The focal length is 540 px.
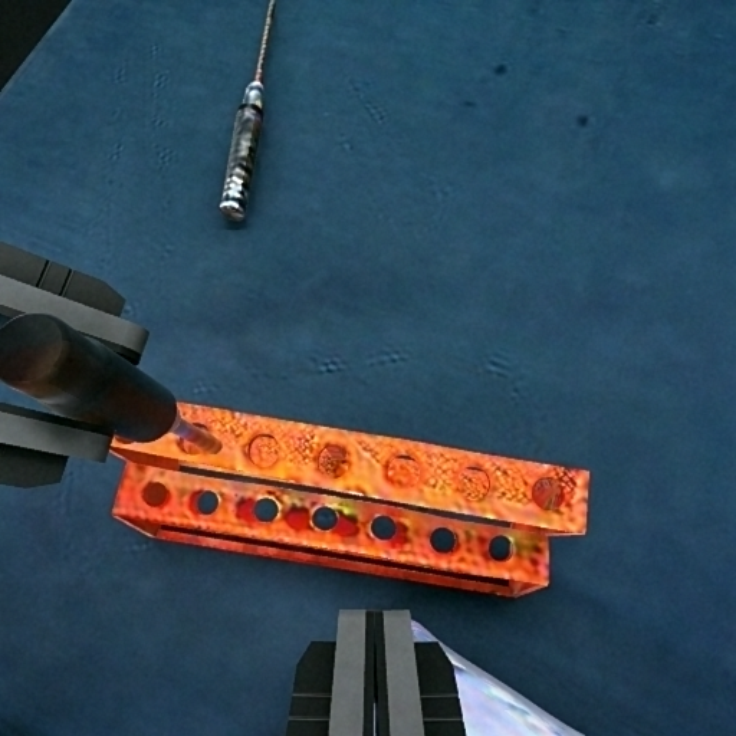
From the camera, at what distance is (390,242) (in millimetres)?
315

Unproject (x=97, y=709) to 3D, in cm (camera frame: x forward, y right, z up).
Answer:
(25.4, -12.7, -16.0)

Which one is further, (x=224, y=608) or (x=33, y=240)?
(x=33, y=240)

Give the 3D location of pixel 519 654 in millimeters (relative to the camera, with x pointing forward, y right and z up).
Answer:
(254, 71, -135)

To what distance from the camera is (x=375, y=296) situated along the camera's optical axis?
12.05 inches

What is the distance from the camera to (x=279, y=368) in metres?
0.30

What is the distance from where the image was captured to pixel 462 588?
0.863 feet

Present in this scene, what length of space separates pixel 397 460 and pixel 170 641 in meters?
0.14

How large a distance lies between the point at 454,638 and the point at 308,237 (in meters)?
0.23

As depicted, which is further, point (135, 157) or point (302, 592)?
point (135, 157)

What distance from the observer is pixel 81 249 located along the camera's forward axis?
320 millimetres

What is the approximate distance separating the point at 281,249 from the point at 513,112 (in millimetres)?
169

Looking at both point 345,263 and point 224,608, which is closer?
point 224,608

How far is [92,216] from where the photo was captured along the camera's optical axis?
1.070ft

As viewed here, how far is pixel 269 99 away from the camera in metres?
0.35

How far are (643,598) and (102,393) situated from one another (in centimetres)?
26.5

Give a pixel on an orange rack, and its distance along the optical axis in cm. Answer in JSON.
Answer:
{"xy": [454, 489], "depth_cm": 19.0}

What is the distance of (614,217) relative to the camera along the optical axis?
1.034ft
